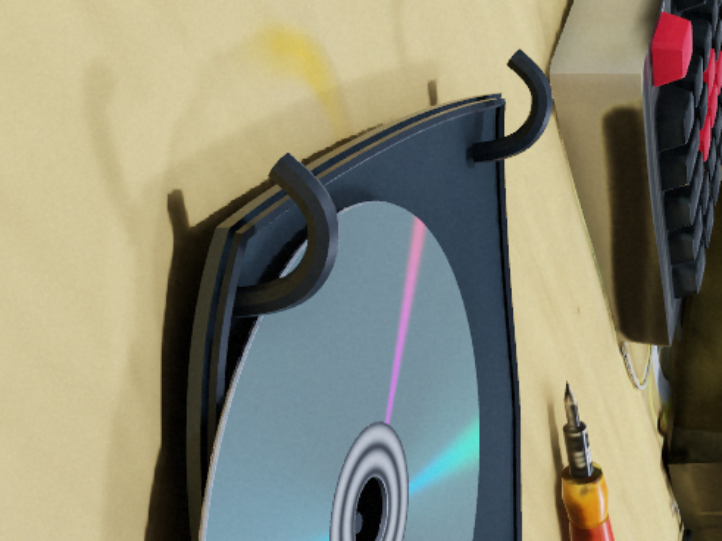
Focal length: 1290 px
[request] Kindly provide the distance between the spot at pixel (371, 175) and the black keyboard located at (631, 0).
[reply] 17.9 centimeters
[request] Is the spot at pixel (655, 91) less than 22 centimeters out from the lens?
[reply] No
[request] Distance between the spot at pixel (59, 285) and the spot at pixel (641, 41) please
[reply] 25.0 centimeters
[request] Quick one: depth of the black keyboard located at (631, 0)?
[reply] 39.9 centimeters
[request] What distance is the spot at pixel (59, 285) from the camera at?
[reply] 18.0 centimeters
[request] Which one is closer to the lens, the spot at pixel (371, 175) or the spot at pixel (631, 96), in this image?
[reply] The spot at pixel (371, 175)
